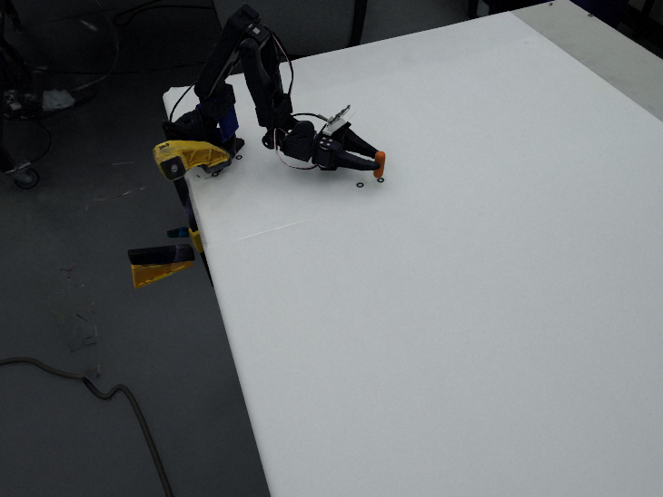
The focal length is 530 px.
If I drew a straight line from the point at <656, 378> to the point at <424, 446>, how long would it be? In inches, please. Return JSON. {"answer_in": 10.5}
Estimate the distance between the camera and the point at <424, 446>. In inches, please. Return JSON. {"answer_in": 21.2}
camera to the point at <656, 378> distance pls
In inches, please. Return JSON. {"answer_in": 22.6}
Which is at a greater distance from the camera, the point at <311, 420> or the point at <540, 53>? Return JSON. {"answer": "point at <540, 53>"}
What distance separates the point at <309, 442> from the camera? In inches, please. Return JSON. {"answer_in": 21.6}
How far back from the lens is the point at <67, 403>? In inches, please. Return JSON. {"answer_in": 63.4}
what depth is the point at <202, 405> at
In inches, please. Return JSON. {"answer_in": 62.2}
